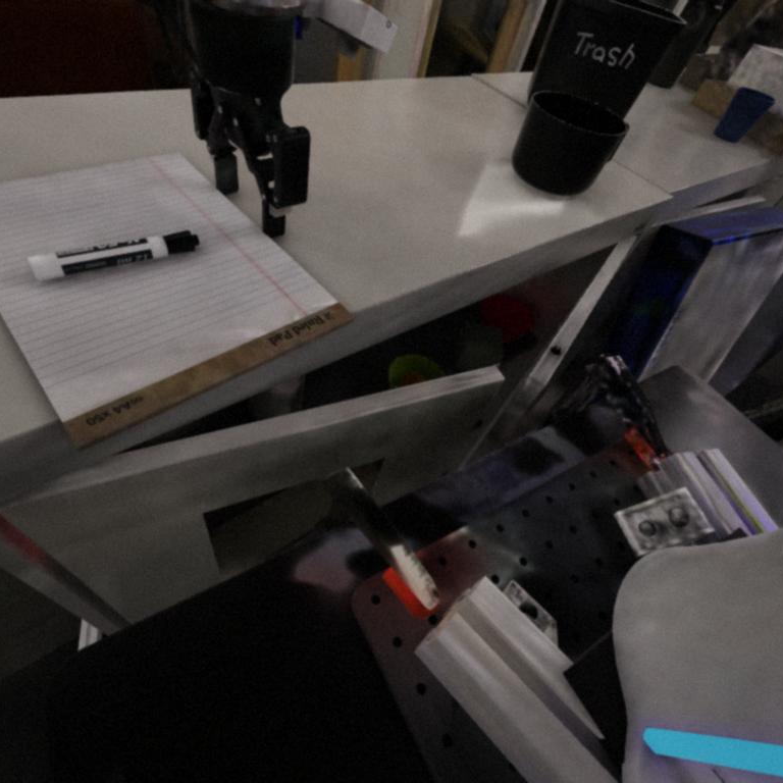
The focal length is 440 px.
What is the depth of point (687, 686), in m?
0.19
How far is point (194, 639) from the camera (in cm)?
24.7
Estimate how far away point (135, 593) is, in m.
0.51
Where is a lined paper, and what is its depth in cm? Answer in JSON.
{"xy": [152, 327], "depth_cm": 32.3}
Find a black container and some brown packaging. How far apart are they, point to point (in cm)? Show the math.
Black container: at (558, 149), depth ≈ 54.4 cm
Brown packaging: at (780, 135), depth ≈ 91.4 cm
Difference in the image plane ≈ 65.8 cm
Depth difference = 91.4 - 54.4 = 37.0 cm
Total distance = sqrt(difference in the image plane^2 + depth difference^2) = sqrt(65.8^2 + 37.0^2) = 75.5 cm
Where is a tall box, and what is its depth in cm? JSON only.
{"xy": [719, 283], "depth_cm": 81.7}
